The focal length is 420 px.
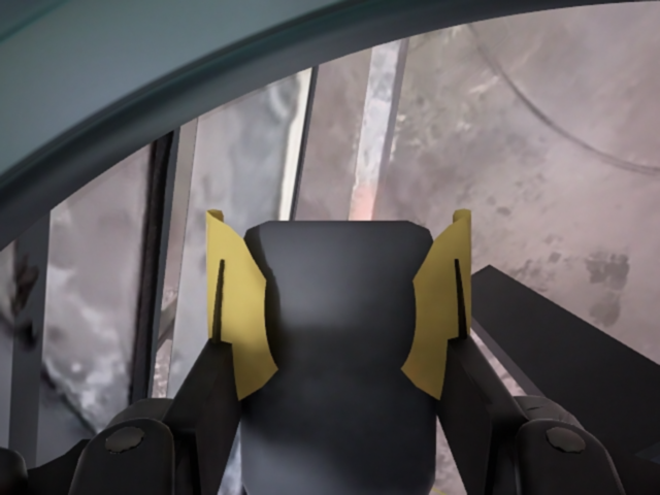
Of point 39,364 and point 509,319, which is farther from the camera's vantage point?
point 509,319

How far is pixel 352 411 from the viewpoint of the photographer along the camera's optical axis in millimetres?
99

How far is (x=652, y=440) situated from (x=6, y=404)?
57.2 cm

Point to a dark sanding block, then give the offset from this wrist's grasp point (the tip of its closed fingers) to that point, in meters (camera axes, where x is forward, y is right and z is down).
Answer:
[325,388], offset (-0.011, -0.003, 0.005)

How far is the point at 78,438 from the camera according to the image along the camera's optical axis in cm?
23.9

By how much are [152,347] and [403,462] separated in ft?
0.634

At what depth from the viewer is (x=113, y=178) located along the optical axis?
21.5cm

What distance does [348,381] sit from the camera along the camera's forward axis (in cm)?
9.8

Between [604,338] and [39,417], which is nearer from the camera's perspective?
[39,417]

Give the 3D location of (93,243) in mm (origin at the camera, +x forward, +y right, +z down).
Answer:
(221, -125, -2)

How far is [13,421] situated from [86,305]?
8.8 cm

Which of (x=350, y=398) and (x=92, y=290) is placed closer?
(x=350, y=398)

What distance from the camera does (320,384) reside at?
98 mm

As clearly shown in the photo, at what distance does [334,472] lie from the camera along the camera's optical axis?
10.1cm

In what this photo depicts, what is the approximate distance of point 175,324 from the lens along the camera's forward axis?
225mm

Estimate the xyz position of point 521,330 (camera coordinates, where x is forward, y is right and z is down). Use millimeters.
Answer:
(769, 351, 152)

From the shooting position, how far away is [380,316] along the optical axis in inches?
3.80

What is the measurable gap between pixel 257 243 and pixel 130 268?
14.9 centimetres
